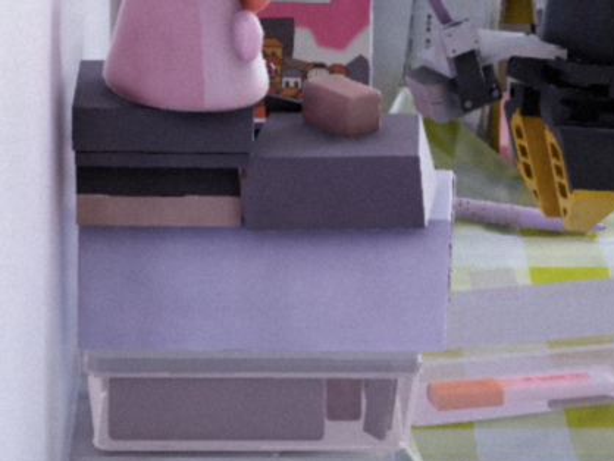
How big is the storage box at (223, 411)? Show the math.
True size ≈ 15.6 cm
Opposite edges: (91, 413), (413, 409)
Size in the image = sqrt((413 - 91)^2 + (413 - 409)^2) = 322 px
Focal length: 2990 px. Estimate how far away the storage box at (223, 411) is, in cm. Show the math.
Distance = focal length * true size / size in the image = 2990 * 15.6 / 322 = 144.9 cm
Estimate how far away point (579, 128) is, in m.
1.64
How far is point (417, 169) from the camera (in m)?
1.41
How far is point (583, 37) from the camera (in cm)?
164.5
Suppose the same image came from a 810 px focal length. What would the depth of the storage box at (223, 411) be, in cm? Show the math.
Distance = focal length * true size / size in the image = 810 * 15.6 / 322 = 39.2 cm
